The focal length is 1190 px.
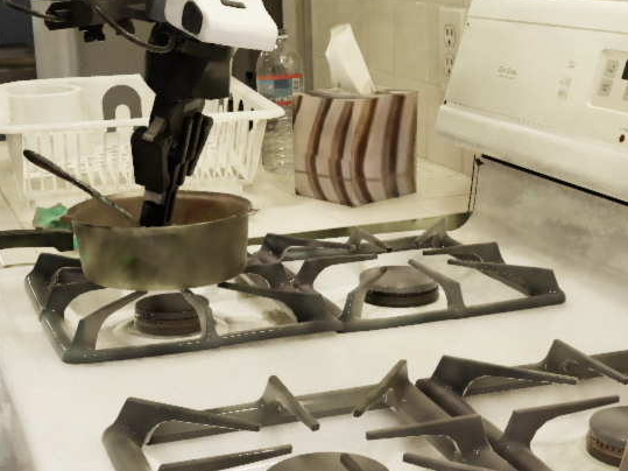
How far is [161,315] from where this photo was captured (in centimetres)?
106.1

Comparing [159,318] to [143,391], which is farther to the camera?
[159,318]

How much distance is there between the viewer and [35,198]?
145.6 cm

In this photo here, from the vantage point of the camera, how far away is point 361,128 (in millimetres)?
1401

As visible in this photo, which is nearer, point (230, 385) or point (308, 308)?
point (230, 385)

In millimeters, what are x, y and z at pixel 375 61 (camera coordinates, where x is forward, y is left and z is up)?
(1825, -95, 269)

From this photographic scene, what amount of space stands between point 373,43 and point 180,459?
1.135 metres

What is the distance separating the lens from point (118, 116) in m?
1.803

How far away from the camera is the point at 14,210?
145.9 cm

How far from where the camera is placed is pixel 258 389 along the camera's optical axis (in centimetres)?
88.2

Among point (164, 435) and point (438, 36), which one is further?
point (438, 36)

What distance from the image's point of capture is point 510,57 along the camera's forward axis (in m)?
1.215

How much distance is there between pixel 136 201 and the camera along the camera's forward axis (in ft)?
3.756

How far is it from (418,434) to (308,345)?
0.254 metres

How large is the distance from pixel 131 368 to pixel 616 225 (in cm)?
48.1

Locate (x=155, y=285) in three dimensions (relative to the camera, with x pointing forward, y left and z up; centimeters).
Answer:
(102.0, 13.5, -4.2)

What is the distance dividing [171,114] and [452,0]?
690 millimetres
